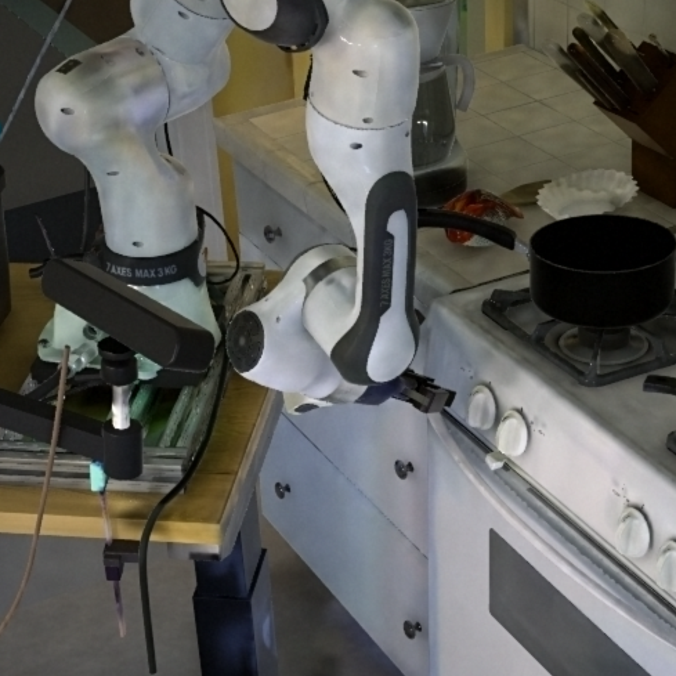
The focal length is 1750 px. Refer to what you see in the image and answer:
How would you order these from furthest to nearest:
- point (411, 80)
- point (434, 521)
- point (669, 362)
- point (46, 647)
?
point (46, 647) → point (434, 521) → point (669, 362) → point (411, 80)

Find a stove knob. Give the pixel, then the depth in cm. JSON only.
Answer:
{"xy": [479, 409], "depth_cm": 224.1}

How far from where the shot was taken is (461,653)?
8.251ft

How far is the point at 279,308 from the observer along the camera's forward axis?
1.921m

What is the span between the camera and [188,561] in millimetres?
3430

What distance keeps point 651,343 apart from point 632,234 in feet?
0.483

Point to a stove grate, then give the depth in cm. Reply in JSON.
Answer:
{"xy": [495, 306], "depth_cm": 233.4}

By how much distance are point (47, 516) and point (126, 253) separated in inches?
12.78

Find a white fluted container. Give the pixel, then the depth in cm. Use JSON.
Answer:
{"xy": [585, 187], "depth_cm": 260.7}

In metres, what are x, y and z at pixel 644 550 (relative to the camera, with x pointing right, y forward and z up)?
(0.344, 1.973, -0.239)

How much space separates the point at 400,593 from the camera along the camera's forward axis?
2.843 metres

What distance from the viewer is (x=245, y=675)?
229.8cm

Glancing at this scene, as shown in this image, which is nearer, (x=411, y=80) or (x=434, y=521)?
(x=411, y=80)

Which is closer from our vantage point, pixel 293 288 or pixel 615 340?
pixel 293 288

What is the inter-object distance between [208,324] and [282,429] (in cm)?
104.8

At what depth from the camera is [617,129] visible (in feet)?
9.341

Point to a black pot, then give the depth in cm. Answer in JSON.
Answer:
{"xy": [637, 289], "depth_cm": 218.3}

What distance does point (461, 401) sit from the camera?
2310 mm

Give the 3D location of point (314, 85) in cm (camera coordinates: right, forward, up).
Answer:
(-2.4, 176.0, 25.4)

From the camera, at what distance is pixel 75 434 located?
1.264m

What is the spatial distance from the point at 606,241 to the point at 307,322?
0.579 m
